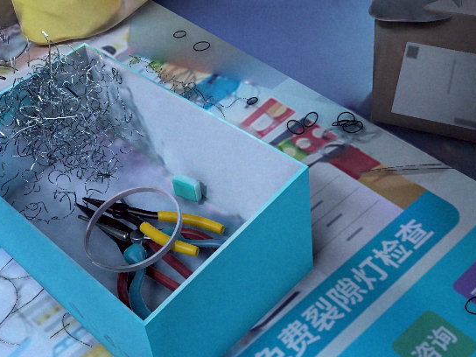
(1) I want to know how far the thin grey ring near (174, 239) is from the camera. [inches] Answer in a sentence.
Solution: From where the picture was taken, the thin grey ring near (174, 239) is about 20.5 in away.
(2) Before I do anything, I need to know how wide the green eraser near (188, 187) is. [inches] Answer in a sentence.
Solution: Measured across, the green eraser near (188, 187) comes to 1.1 in.
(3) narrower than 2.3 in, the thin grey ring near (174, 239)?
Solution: nope
